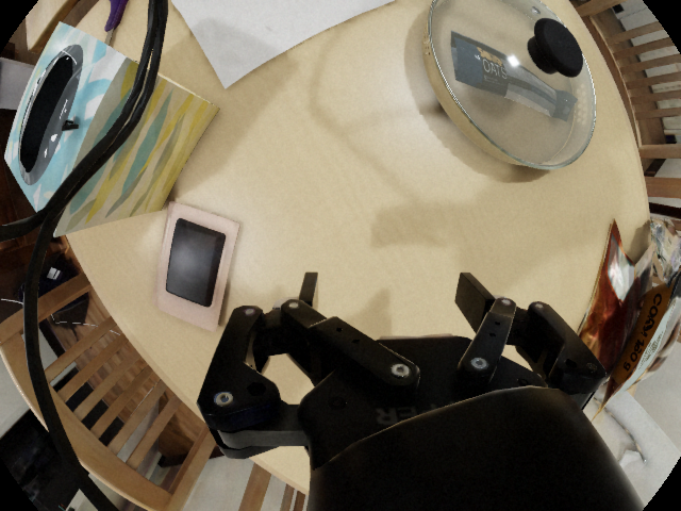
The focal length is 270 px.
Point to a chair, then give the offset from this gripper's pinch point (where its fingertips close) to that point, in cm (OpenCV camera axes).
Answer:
(202, 444), offset (-32.1, 38.4, 25.4)

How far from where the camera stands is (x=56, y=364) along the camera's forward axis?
0.271 m

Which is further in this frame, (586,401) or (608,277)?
(608,277)

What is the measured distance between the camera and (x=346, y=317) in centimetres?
25.2

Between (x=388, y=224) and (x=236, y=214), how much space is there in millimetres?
133

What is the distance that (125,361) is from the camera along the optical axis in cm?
42.3

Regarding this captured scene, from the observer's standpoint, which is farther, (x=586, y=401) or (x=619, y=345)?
(x=619, y=345)

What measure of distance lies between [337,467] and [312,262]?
20.2 cm

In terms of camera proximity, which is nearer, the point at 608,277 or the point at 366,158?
the point at 366,158

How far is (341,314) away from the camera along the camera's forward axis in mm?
251

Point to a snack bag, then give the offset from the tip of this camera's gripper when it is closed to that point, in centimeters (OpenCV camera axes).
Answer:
[621, 379], offset (38.0, 16.5, 3.9)

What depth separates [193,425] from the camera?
1282 millimetres

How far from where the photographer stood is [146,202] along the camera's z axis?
18.7 centimetres

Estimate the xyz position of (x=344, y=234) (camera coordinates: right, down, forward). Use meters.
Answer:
(0.003, -0.018, 0.232)

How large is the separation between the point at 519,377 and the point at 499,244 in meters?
0.199

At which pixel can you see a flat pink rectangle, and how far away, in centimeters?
(199, 246), 21.8 centimeters

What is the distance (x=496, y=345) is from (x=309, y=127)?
0.205 metres

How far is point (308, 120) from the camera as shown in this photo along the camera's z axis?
0.679 ft

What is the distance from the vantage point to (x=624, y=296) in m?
0.226

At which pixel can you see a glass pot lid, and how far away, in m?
[481,54], 0.151 m

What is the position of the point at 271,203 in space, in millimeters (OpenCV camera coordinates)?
(-58, -44, 224)
